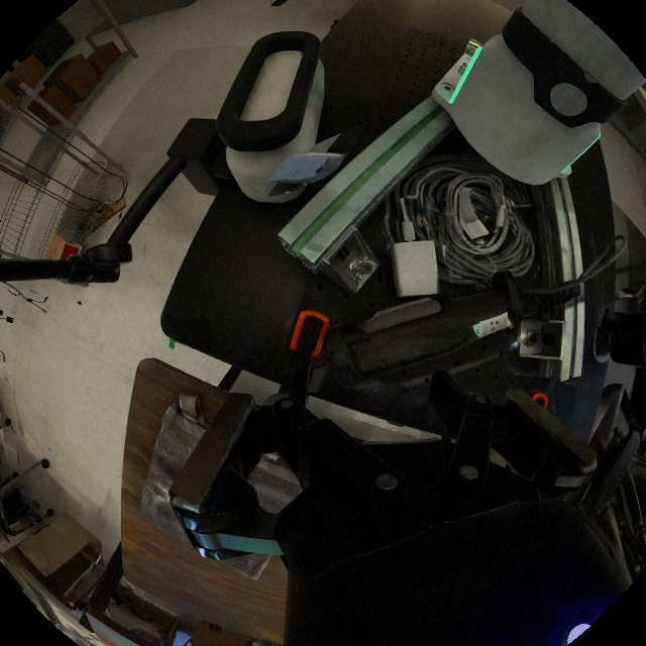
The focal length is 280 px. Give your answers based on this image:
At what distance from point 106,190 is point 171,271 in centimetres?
69.6

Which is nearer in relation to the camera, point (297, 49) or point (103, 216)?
point (297, 49)

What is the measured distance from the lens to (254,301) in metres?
0.268

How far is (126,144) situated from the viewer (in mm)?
1029

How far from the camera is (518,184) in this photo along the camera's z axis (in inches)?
10.09

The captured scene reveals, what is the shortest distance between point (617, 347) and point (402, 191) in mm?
357

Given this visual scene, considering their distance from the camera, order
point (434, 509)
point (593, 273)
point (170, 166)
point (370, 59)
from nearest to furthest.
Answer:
point (434, 509)
point (593, 273)
point (170, 166)
point (370, 59)

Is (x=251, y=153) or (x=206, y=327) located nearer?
(x=251, y=153)

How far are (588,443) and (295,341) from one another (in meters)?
0.912

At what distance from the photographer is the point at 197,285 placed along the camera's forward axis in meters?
0.269

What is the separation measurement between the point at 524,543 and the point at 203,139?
0.333m

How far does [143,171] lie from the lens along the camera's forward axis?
101.7 centimetres

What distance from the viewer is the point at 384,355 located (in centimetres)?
20.4

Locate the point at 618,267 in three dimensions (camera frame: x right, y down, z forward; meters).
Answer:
(1.794, -0.334, 0.982)

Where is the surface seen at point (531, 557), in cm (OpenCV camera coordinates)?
(3.0, 3.4, 2.1)

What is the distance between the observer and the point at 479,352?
0.249m

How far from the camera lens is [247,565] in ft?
0.736
